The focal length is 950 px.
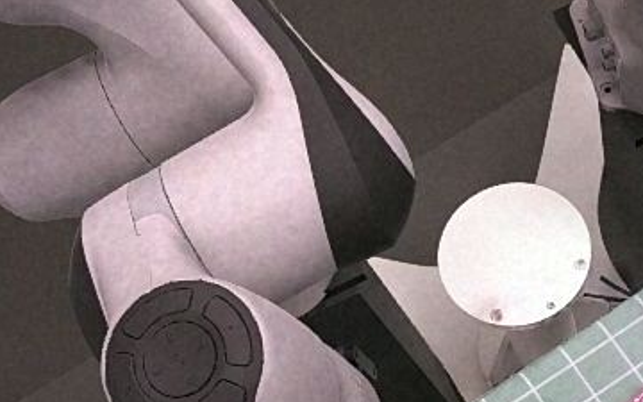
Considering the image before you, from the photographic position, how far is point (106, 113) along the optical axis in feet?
2.43

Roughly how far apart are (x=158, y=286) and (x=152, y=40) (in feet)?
1.12

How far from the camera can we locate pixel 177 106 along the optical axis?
73.9 cm

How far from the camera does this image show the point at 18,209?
77.4 cm

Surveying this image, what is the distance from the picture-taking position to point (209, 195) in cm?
47.3

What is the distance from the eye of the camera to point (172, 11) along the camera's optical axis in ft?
2.40

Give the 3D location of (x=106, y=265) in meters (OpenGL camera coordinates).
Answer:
(-0.101, -0.031, -0.469)

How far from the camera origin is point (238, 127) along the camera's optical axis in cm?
49.2

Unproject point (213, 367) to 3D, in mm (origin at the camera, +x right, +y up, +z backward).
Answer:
(-44, -69, -404)

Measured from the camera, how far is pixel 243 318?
409 mm

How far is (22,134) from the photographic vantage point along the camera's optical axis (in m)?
0.75

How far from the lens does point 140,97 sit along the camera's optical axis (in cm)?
73.6

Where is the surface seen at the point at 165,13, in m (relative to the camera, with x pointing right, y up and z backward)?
(-0.115, 0.140, -0.729)

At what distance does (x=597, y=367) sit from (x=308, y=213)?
55.6 cm
